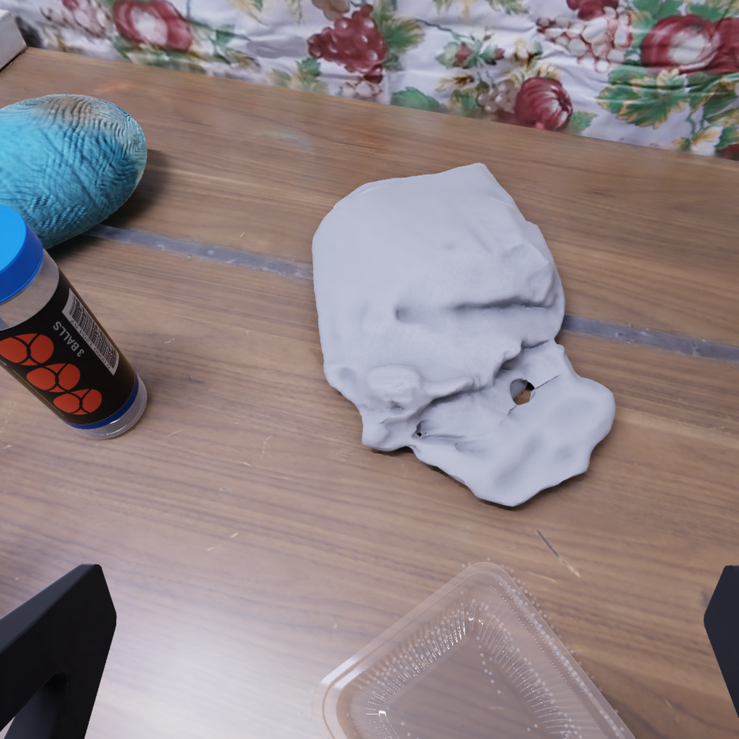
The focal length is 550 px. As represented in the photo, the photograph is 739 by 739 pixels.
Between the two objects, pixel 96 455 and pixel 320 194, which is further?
pixel 320 194

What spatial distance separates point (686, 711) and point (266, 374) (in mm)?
366

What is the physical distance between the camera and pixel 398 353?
0.418m

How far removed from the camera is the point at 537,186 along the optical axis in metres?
0.570

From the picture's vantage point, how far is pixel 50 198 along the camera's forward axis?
0.468 meters

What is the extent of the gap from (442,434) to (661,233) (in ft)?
1.063

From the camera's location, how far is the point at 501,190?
1.703 ft

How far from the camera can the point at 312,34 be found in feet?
1.961

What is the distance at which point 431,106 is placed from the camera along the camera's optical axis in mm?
647

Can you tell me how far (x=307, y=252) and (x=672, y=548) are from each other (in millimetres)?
386

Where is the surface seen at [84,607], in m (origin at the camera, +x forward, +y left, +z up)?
(0.083, 0.043, -0.036)

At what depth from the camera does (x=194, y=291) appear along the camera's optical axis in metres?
0.502

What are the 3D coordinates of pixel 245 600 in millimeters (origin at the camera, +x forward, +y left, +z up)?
(367, 83, -154)

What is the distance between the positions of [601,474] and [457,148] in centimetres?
38.2

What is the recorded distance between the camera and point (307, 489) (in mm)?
406

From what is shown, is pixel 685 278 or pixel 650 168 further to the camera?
pixel 650 168

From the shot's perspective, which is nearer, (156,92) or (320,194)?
(320,194)

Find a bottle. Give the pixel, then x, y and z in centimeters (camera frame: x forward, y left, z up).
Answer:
(81, 352), at (34.7, 18.2, 1.1)
